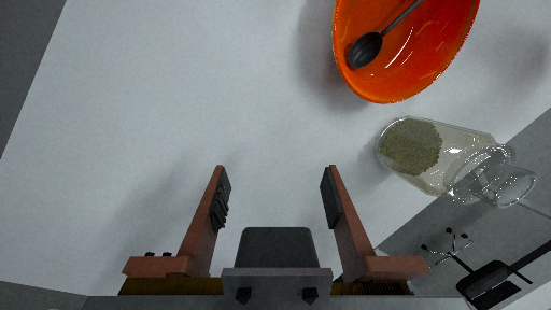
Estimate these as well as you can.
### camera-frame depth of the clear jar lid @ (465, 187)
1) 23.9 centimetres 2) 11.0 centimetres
1

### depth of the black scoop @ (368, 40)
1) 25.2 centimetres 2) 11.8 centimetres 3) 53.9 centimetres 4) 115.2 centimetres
1

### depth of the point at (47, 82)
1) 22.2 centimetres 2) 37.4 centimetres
1

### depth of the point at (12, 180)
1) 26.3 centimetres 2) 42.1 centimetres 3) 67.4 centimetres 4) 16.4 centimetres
1

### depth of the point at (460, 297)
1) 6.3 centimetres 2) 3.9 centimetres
1

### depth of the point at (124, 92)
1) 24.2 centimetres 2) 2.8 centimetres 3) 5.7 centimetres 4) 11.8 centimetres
1

